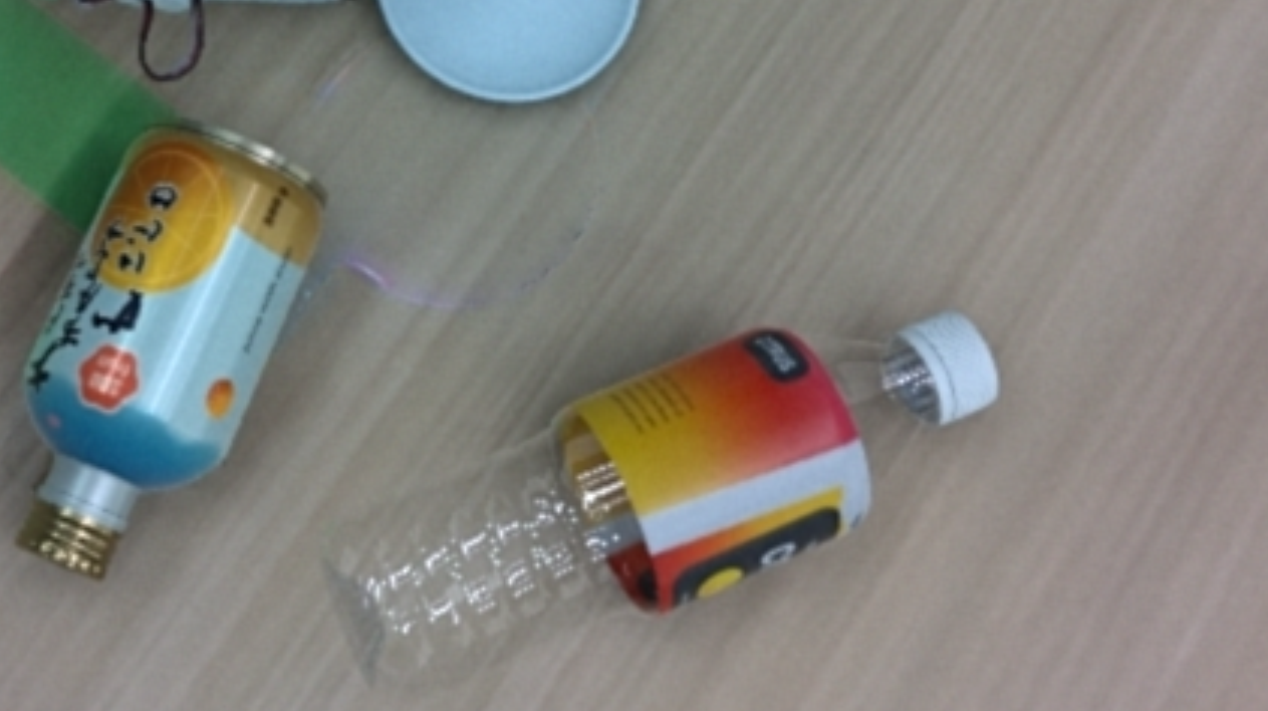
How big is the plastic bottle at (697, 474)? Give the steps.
Real size ≈ 19.3 cm
Endpoints: (340, 623), (930, 379)
Size in pixels = √((930 − 340)² + (623 − 379)²) = 638 px
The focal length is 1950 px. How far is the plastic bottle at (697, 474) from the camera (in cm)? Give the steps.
Depth = focal length × real size ÷ size in pixels = 1950 × 19.3 ÷ 638 = 59.0 cm
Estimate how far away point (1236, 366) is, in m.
0.66
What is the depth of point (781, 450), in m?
0.56
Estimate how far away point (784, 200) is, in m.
0.65
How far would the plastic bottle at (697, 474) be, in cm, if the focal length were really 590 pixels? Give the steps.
Depth = focal length × real size ÷ size in pixels = 590 × 19.3 ÷ 638 = 17.8 cm
